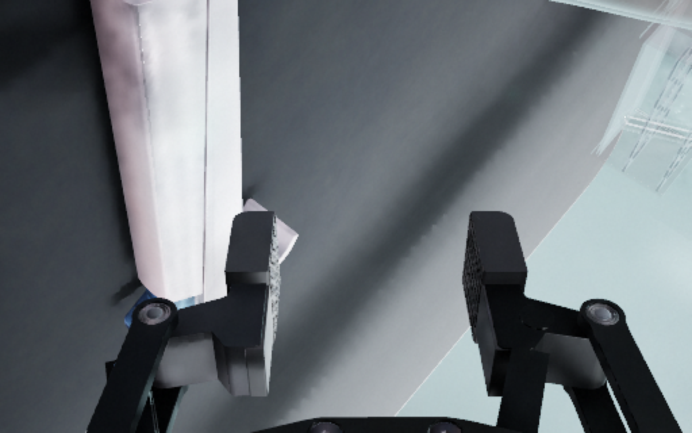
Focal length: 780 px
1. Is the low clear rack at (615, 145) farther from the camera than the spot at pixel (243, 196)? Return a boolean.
True
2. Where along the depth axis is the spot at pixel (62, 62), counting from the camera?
16.5 centimeters
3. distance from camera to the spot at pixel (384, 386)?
60.8 centimeters
